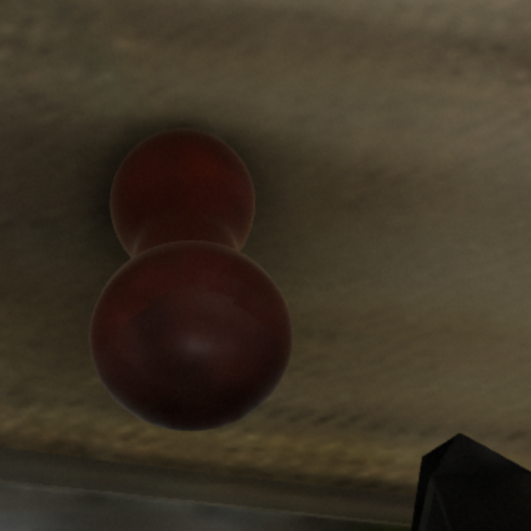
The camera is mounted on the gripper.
> What distance separates the dark red knobbed peg from the camera?
0.144 m
> Can I get the width of the dark red knobbed peg?
0.022 m
